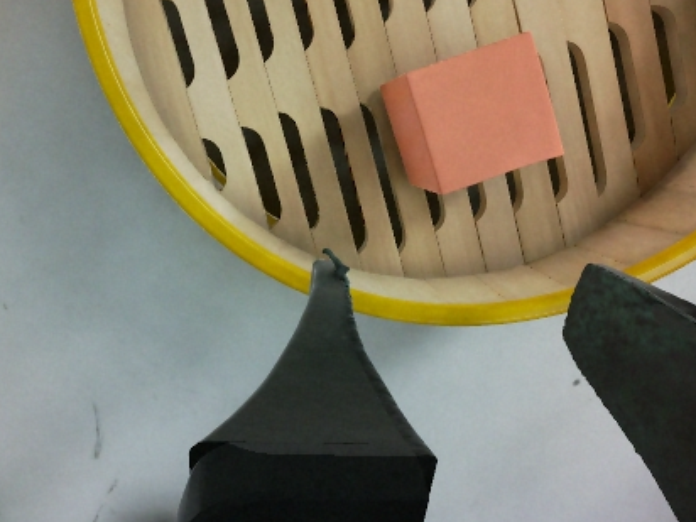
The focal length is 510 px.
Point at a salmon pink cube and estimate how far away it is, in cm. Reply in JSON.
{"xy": [436, 112], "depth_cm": 13.8}
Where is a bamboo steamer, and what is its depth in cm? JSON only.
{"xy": [456, 257], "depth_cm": 17.9}
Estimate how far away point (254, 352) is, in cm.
21.3
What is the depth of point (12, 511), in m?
0.225
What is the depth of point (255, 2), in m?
0.196
